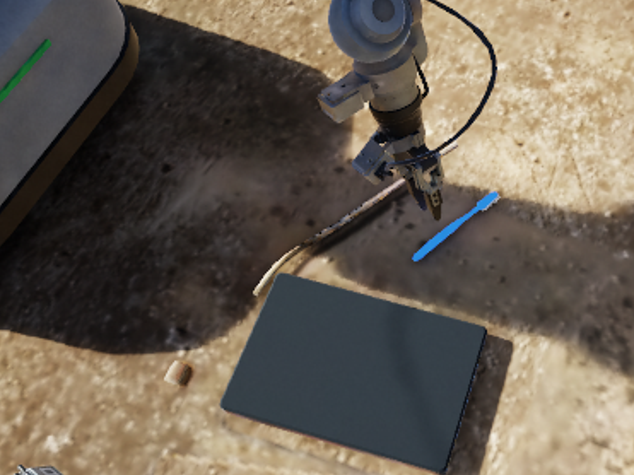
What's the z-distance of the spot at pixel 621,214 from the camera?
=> 1.106m
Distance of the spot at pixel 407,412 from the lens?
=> 0.970m
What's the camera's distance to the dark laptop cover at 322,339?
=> 1.043m
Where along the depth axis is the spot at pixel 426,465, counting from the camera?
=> 0.931m
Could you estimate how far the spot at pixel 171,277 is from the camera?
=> 1.159m
